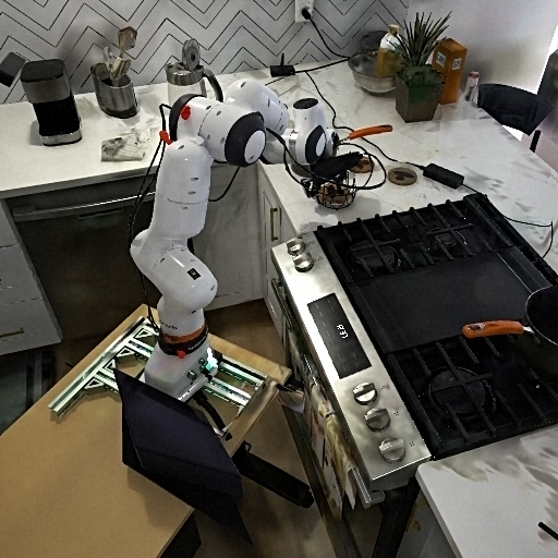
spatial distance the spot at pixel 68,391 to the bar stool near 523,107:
6.3 ft.
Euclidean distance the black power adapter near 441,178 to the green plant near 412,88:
1.3 ft.
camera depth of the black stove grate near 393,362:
4.2 ft.
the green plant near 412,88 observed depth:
6.6 ft.
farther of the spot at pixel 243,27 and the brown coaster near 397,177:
The spot at pixel 243,27.
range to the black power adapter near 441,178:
6.0 ft.
